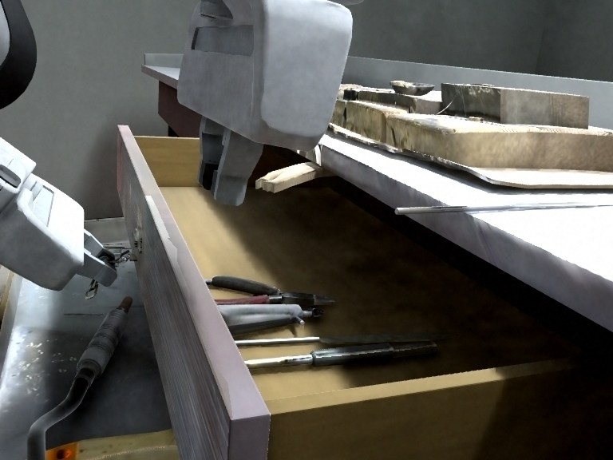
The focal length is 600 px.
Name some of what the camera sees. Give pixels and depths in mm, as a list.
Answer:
- flat file (363, 339): 530 mm
- wooden bench pin (289, 175): 615 mm
- grey rotary grinder handpiece (99, 343): 609 mm

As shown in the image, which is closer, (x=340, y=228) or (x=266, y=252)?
(x=266, y=252)

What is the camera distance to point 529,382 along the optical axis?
13.07 inches

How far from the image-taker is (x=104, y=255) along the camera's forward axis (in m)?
0.628

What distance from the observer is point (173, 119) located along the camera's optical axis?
173.1 centimetres

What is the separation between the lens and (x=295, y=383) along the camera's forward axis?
17.94 inches

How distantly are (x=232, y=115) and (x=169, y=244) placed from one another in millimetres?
166

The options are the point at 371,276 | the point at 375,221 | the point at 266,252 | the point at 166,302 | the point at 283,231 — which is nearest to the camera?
the point at 166,302

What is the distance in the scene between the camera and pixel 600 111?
990 mm

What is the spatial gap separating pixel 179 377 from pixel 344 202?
2.254 feet

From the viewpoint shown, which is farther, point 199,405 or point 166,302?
point 166,302

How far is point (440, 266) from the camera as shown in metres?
0.754

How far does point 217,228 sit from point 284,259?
0.456ft

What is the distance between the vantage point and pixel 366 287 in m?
0.659

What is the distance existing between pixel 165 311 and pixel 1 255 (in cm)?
16.0

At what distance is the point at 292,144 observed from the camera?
0.292 meters

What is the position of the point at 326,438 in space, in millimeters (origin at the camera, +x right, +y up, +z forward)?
(9, -100, 288)

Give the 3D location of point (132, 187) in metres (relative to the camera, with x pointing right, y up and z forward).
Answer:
(-0.209, 0.051, 0.719)
